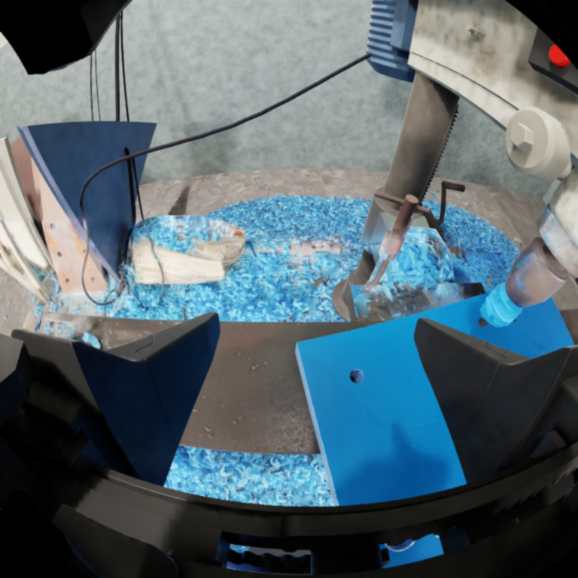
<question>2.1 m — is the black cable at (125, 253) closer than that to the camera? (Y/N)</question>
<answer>Y</answer>
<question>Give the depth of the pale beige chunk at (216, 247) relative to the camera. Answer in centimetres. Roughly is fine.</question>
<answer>The pale beige chunk at (216, 247) sits about 94 cm away.</answer>
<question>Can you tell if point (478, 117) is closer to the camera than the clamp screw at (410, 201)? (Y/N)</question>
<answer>N</answer>
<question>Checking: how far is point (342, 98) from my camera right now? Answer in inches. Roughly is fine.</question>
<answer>Maybe 44 in.</answer>
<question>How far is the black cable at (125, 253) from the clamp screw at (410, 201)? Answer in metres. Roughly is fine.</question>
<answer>roughly 1.03 m</answer>
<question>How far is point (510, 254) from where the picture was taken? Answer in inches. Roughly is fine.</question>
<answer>About 47 in.</answer>
